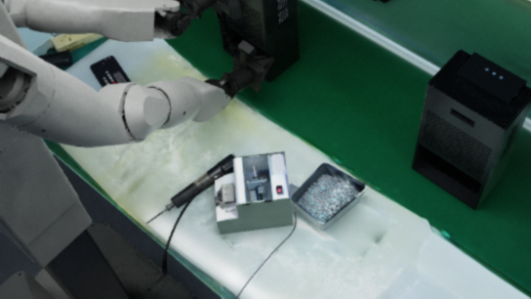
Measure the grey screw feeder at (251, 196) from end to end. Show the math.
Actual size ~ 17.8 cm
Edges: (247, 156), (256, 229)
Size in the image = sqrt((256 - 247)**2 + (229 - 156)**2) = 74 px
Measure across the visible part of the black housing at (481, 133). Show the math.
Actual size ~ 24.0 cm
Edges: (422, 109), (514, 147)
Size in the image = sqrt((514 - 422)**2 + (147 - 109)**2) = 100 px
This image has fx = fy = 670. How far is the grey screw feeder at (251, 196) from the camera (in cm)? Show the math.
Depth = focal length * actual size / size in the image = 670 * 17.8 / 74 = 161.2 cm
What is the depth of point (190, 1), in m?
1.586
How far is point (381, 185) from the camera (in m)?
1.709
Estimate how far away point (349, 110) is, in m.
1.847
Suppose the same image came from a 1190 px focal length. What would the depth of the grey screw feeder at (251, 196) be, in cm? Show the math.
Depth = focal length * actual size / size in the image = 1190 * 17.8 / 74 = 286.2 cm
